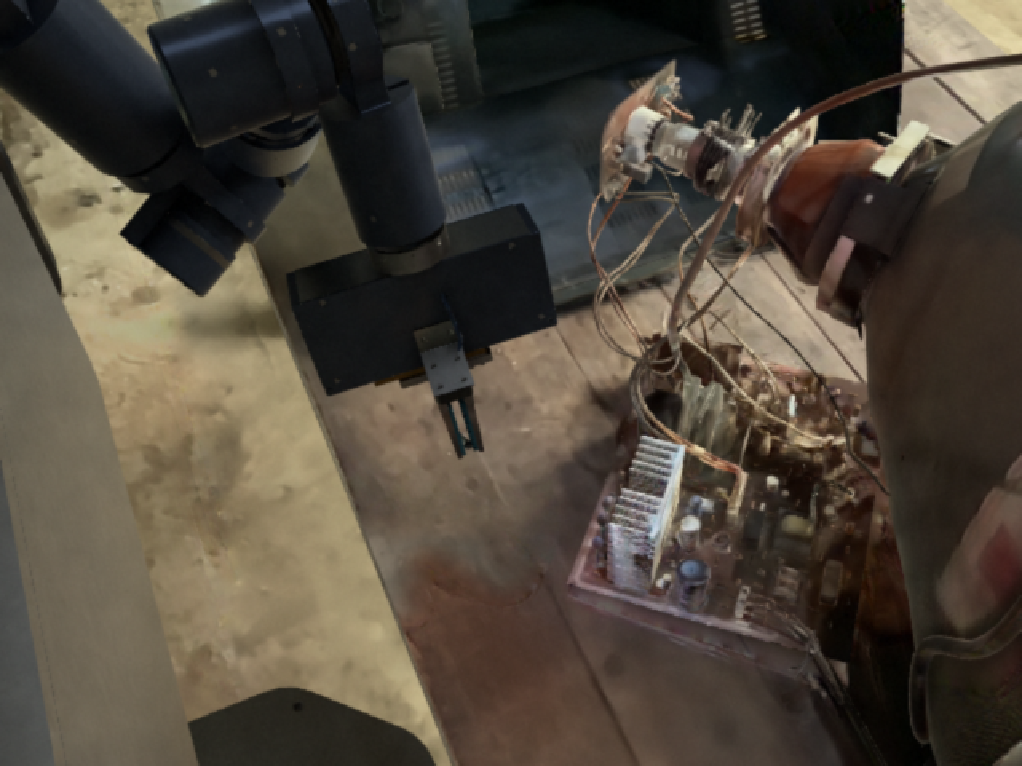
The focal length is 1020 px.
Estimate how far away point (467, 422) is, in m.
0.72
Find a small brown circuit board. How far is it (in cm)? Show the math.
Location: (626, 144)
Endpoints: (600, 186), (678, 78)
Apparent size = sqrt((678 - 600)^2 + (186 - 78)^2) = 133 px
True size ≈ 9.2 cm
Distance = focal length * true size / apparent size = 1020 * 9.2 / 133 = 70.6 cm
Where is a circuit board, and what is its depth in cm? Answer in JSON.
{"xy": [735, 450], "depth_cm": 78.6}
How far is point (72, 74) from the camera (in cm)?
61.5
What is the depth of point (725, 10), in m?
1.02
